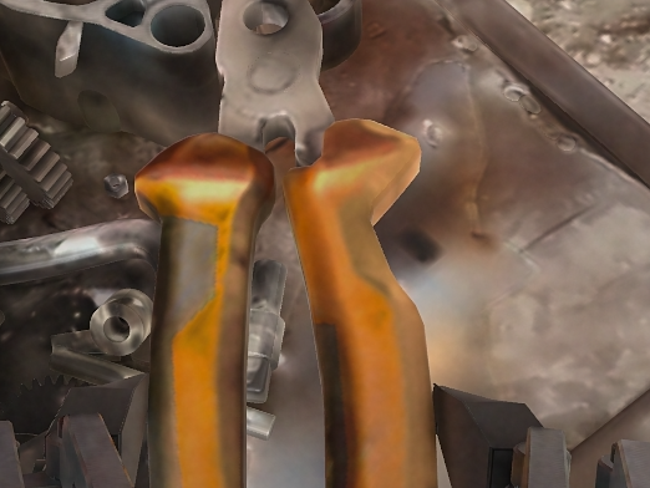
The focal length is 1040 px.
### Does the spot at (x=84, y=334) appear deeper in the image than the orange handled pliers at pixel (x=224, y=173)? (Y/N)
Y.

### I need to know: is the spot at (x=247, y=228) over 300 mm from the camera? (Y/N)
N.

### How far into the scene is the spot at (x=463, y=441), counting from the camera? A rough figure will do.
About 20 cm.

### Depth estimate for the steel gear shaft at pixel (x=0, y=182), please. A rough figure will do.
About 34 cm.

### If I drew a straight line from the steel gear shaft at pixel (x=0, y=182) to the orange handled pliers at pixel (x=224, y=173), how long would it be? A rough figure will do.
About 12 cm.

